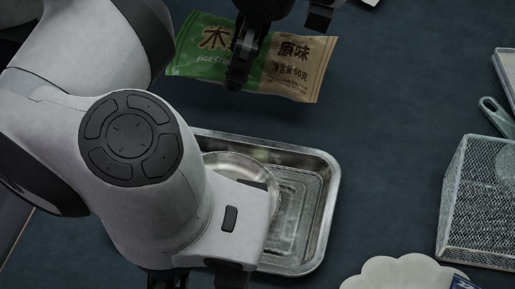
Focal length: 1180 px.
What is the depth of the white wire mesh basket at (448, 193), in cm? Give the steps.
Actual size ≈ 14.5 cm
Edges: (474, 265), (488, 136)
Size in the image = √((488 - 474)² + (265 - 136)²) = 130 px
Distance = focal length × actual size / size in the image = 1180 × 14.5 / 130 = 131.6 cm
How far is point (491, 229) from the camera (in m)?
1.288
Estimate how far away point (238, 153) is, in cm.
138.0
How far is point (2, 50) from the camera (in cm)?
154.6
